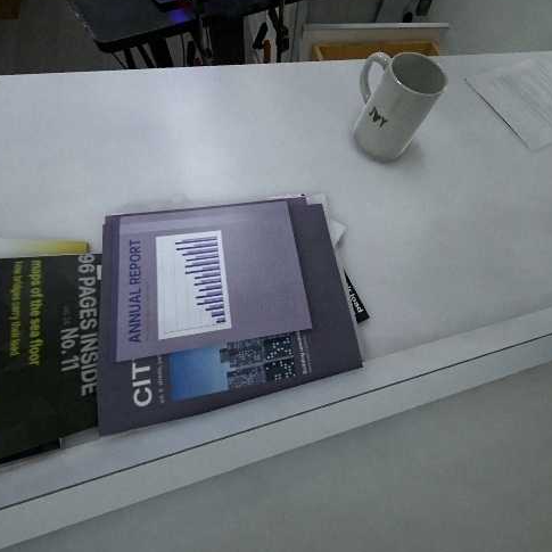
How far is the white mug located at 385,114 from where the picture was taken?
=> 12.6 in
How far is the purple magazine located at 204,298 from where the picture was taken?
=> 10.1 in
How far is the point at 421,99 from where the picture was taken?
=> 11.4 in
How far is the point at 173,27 from where the picture was taken?
=> 16.8 in
How far is the point at 412,477 from where the picture was taken?
=> 4.2 in
